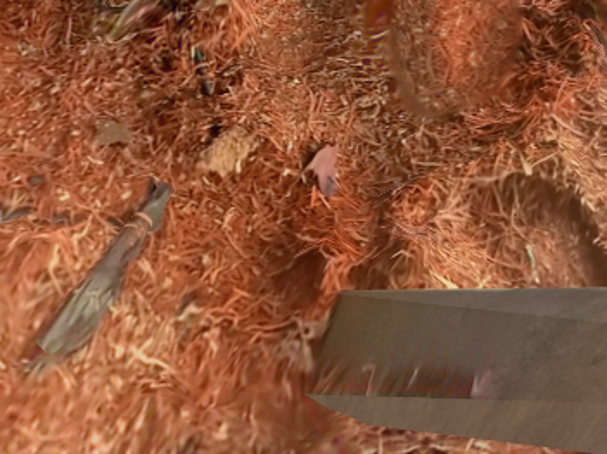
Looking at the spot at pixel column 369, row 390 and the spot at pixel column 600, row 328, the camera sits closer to the spot at pixel column 600, row 328.
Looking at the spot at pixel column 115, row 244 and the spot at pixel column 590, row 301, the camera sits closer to the spot at pixel column 590, row 301.
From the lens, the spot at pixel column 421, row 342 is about 4 ft away.
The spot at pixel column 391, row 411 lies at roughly 4 ft from the camera.
